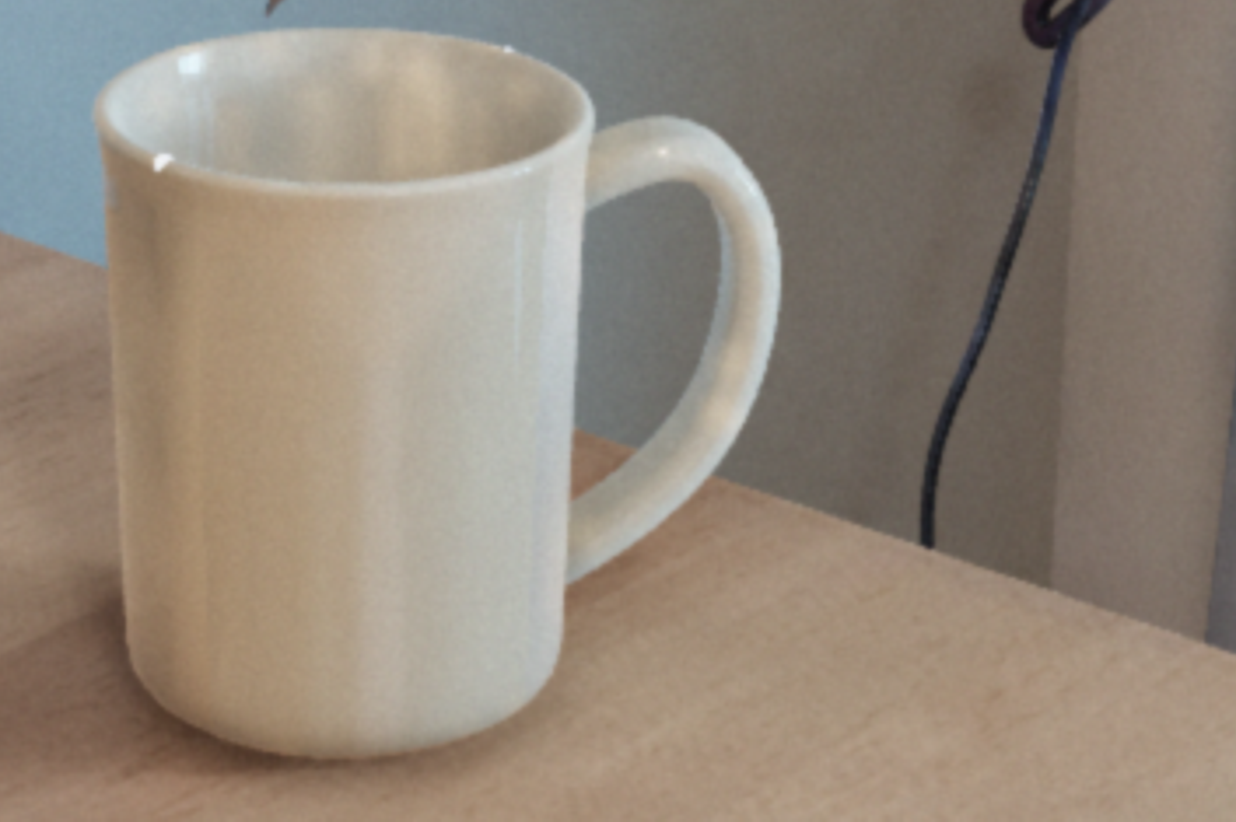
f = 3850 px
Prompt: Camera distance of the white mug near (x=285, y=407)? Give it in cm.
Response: 58.1

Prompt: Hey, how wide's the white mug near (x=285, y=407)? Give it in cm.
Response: 10.5

